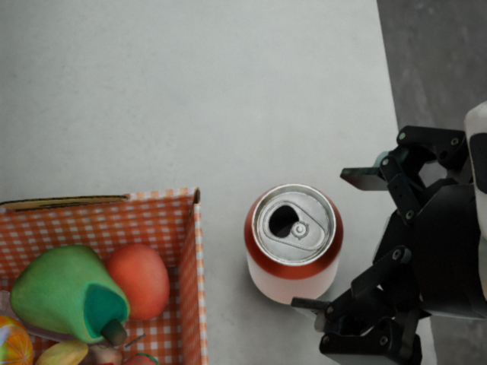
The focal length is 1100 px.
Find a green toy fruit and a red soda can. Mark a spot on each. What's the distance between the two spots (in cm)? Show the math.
Green toy fruit: pixel (69, 299), depth ≈ 73.8 cm
Red soda can: pixel (279, 239), depth ≈ 70.7 cm
Gap across the image ≈ 14.6 cm
Depth gap = 73.8 − 70.7 = 3.1 cm
Total distance = √(gap across the image² + depth gap²) = √(14.6² + 3.1²) = 14.9 cm
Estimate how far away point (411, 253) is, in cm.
62.3
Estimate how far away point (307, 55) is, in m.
0.868
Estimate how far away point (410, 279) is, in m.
0.616
